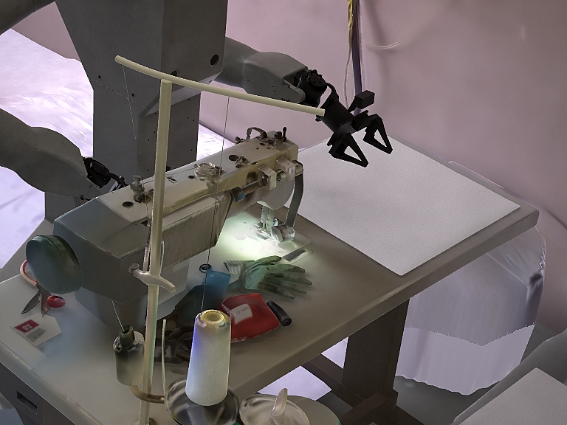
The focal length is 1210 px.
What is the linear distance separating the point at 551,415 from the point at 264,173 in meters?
0.92

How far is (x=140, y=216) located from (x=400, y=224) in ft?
2.25

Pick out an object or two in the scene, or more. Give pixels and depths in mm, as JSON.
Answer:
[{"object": "red handled scissors", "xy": [32, 302], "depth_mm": 2314}, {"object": "handwheel", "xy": [59, 256], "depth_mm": 2107}, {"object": "red packet", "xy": [260, 317], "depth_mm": 2283}, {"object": "white thread cone", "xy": [210, 392], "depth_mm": 1968}, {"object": "printed card", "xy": [45, 328], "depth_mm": 2252}, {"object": "green work glove", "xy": [266, 277], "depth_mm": 2421}]

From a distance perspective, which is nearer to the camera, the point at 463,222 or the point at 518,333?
the point at 463,222

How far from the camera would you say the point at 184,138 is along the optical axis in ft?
8.81

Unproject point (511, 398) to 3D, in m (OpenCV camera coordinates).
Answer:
(0.529, 0.432, 2.802)

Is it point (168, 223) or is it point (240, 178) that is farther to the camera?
point (240, 178)

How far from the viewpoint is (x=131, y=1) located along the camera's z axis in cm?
242.8

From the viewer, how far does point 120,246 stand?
2.13 meters

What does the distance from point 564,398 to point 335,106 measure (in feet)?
2.89

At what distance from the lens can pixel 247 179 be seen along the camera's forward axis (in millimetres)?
2393

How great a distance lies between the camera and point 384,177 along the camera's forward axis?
2821mm

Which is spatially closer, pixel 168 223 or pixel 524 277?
pixel 168 223

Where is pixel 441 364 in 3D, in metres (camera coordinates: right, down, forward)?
(0.428, 0.412, 3.285)

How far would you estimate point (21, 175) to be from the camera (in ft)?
7.64

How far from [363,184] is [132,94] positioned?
0.59 metres

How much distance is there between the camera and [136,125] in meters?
2.56

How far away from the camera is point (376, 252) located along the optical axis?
100.67 inches
